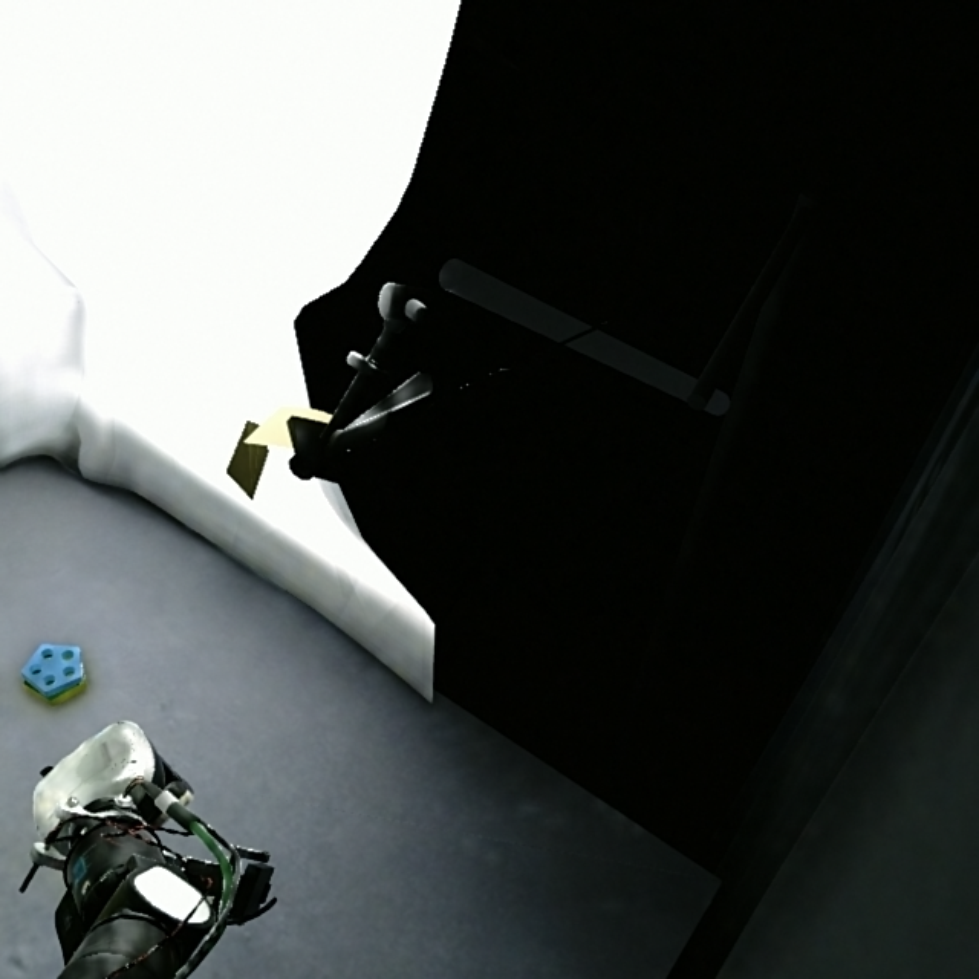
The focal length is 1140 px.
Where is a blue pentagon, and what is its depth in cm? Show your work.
Location: (37, 661)
Edge pixels: (21, 670), (82, 670)
Apparent size = 82 − 21 = 61 px
True size ≈ 5.3 cm
Distance = focal length × true size / apparent size = 1140 × 5.3 / 61 = 99.0 cm
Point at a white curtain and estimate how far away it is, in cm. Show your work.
Location: (320, 556)
Edge pixels: (264, 491), (432, 684)
Apparent size = √((432 − 264)² + (684 − 491)²) = 256 px
True size ≈ 23.4 cm
Distance = focal length × true size / apparent size = 1140 × 23.4 / 256 = 104.2 cm
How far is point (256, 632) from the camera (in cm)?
110.9
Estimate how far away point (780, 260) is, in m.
0.902
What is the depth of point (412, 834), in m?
0.982
